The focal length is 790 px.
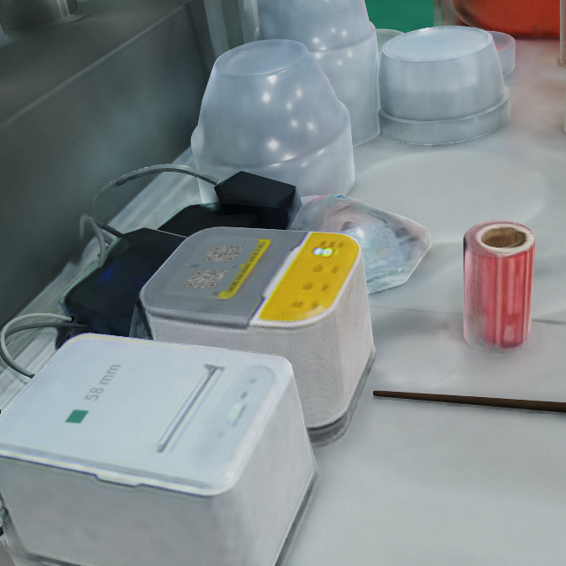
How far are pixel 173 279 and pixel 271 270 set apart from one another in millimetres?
66

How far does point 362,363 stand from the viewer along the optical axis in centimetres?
55.3

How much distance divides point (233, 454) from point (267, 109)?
1.452ft

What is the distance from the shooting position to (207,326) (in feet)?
1.615

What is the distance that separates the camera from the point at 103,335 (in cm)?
49.4

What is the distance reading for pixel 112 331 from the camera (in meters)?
0.613

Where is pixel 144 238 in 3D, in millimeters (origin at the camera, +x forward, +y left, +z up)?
(677, 119, 38)

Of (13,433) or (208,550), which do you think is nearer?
(208,550)

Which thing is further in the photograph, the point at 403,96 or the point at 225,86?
the point at 403,96

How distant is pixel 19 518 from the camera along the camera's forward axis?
44.9 cm

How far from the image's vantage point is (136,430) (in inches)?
16.32

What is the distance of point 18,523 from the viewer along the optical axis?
17.83 inches

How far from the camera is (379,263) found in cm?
65.8

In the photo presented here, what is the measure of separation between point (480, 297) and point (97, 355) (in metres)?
0.263

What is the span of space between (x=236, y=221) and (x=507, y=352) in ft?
0.847

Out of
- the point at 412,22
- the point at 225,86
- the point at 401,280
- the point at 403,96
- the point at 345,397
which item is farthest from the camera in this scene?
the point at 412,22

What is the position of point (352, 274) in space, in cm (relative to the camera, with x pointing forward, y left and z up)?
(51.3, -4.5, 0.5)
